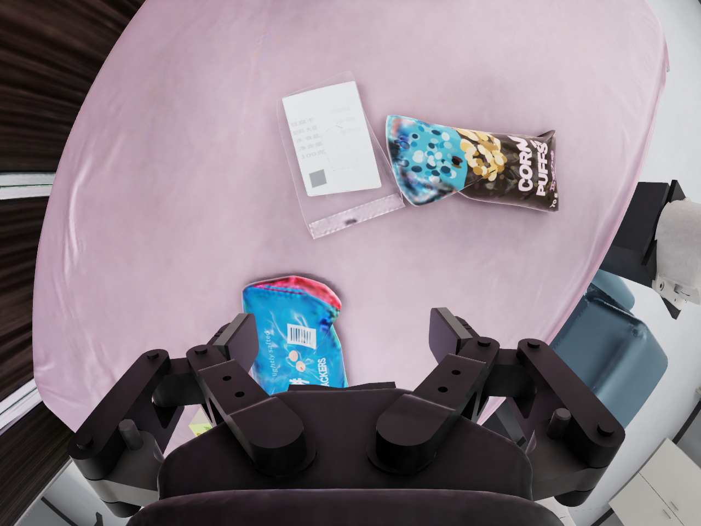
Depth check: is the surface at [72, 456] in front of the surface at [293, 369] from the camera's point of view?
=> Yes
Let me know the depth of the white packet at pixel [324, 171].
=> 268 millimetres
At what distance from the camera does the surface at [404, 490] appear?
=> 24 millimetres
For this image, determine the depth of the surface at [273, 356].
=> 296 millimetres
Not the pixel distance, the real one: how far is the surface at [72, 456] from the surface at [273, 356]?
=> 264 millimetres
Camera-to-surface at [481, 406] range?
=> 91 millimetres
So how far away from us is the surface at [527, 146] in this picture?
=> 252 millimetres
Could you check if the surface at [589, 308] is closer to the camera than 1000 millimetres?
=> Yes
